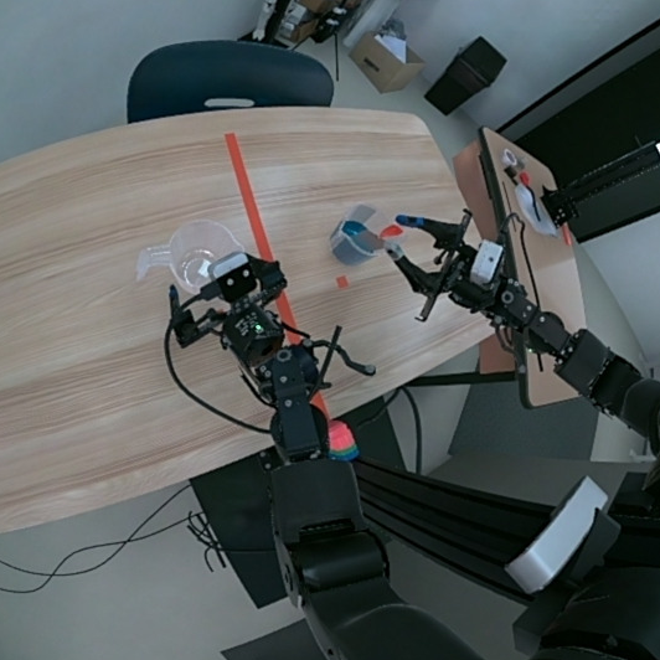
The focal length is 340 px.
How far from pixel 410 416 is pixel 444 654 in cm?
138.2

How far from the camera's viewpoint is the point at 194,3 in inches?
34.21

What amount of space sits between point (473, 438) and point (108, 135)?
1833 millimetres

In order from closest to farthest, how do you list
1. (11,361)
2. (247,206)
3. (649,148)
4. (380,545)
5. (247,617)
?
(380,545) → (11,361) → (247,206) → (649,148) → (247,617)

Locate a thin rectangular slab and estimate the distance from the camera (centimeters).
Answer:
(374, 241), 46.7 centimeters

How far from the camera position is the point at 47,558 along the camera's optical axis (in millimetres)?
728

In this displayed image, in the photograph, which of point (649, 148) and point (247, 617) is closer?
point (649, 148)

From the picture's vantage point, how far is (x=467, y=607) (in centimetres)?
57.1

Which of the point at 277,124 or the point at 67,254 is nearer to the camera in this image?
the point at 67,254

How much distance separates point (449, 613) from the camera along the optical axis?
0.573 metres

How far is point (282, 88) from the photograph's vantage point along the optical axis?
59.9 cm

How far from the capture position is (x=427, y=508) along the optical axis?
28.7 centimetres

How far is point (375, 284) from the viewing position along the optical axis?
0.603 m

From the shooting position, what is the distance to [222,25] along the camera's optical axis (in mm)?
1192

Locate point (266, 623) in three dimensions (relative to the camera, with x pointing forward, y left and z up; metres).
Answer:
(1.014, 0.264, -1.222)

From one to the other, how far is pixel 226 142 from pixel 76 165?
276mm

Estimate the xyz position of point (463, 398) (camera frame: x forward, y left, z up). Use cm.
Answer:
(158.7, -67.0, -35.1)

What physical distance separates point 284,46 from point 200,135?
167.3 cm
